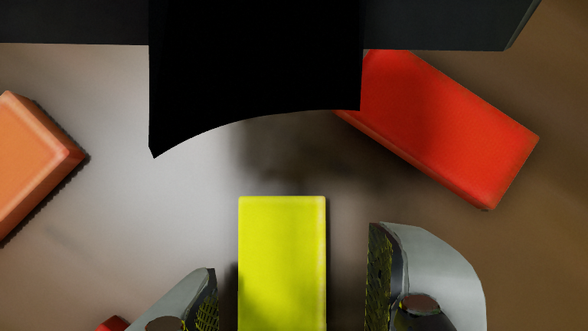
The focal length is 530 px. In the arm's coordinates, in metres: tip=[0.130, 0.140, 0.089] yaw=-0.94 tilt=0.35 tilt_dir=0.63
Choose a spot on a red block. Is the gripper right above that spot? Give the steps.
Red block: pixel (434, 130)
Where the gripper would land: (292, 280)
Error right in the image ≈ 0.046 m
Error up in the image ≈ 0.048 m
Image right, in the arm's axes = (cos(yaw), sin(yaw)) = (cos(-0.94), sin(-0.94)) = (0.590, -0.808)
Image up, in the arm's axes = (-sin(yaw), cos(yaw)) = (0.808, 0.590)
Move = error right × image right + error up × image up = 0.046 × (0.590, -0.808) + 0.048 × (0.808, 0.590) = (0.066, -0.009) m
New position = tip + move = (0.130, 0.140) + (0.066, -0.009) = (0.196, 0.131) m
Distance to move = √(0.066² + (-0.009)²) = 0.067 m
Lined up (within 0.02 m)? 0.067 ≥ 0.02, so no
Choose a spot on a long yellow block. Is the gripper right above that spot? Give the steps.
Long yellow block: pixel (277, 224)
Where the gripper would land: (292, 280)
Error right in the image ≈ -0.005 m
Error up in the image ≈ 0.017 m
Image right, in the arm's axes = (cos(yaw), sin(yaw)) = (cos(-0.94), sin(-0.94)) = (0.590, -0.808)
Image up, in the arm's axes = (-sin(yaw), cos(yaw)) = (0.808, 0.590)
Move = error right × image right + error up × image up = -0.005 × (0.590, -0.808) + 0.017 × (0.808, 0.590) = (0.011, 0.014) m
New position = tip + move = (0.130, 0.140) + (0.011, 0.014) = (0.141, 0.154) m
Distance to move = √(0.011² + 0.014²) = 0.018 m
Lined up (within 0.02 m)? 0.018 < 0.02, so yes
